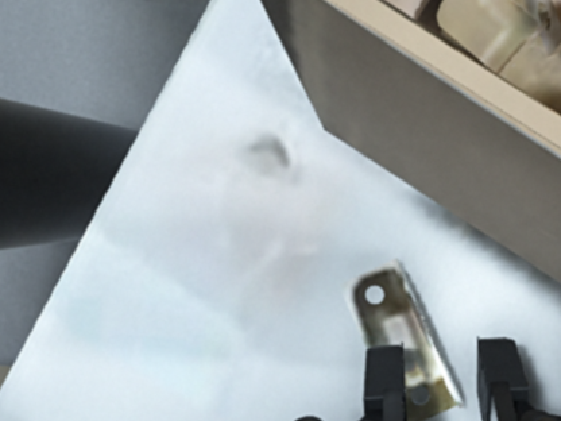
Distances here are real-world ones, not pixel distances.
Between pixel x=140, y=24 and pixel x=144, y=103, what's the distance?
approximately 9.7 centimetres
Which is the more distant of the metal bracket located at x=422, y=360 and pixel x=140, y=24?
pixel x=140, y=24
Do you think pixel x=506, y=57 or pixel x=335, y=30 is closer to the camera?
pixel x=335, y=30
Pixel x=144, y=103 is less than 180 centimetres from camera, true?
yes
